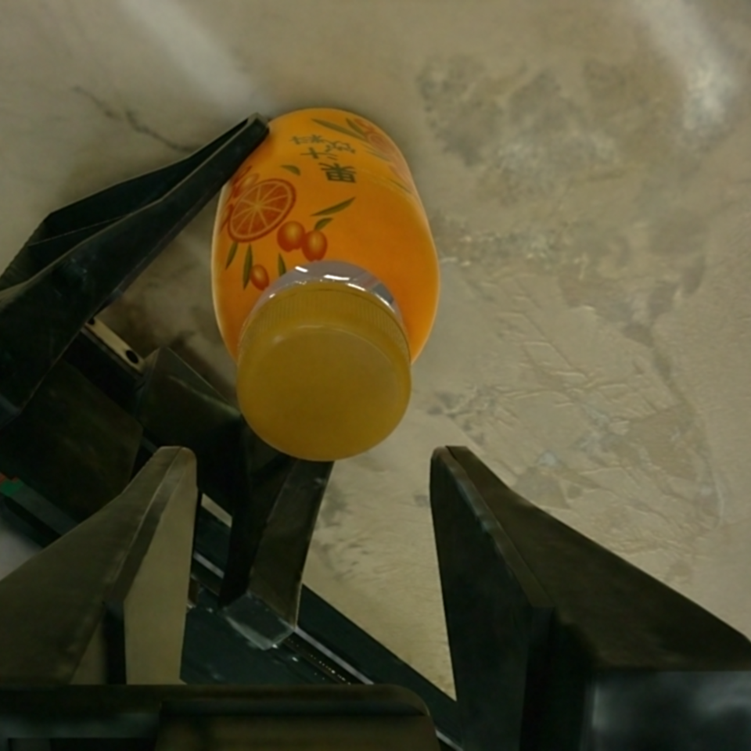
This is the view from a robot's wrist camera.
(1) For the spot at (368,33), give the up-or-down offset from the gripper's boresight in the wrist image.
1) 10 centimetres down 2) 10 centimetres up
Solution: 2
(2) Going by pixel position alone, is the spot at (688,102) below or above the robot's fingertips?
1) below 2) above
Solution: 2
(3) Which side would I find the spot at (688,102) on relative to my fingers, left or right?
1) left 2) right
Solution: 2
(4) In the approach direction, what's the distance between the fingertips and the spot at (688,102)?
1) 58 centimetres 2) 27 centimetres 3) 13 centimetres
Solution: 3
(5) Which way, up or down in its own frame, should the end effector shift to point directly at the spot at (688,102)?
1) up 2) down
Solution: 1
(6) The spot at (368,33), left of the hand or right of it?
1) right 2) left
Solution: 1
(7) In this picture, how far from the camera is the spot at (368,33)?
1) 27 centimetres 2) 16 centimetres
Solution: 1
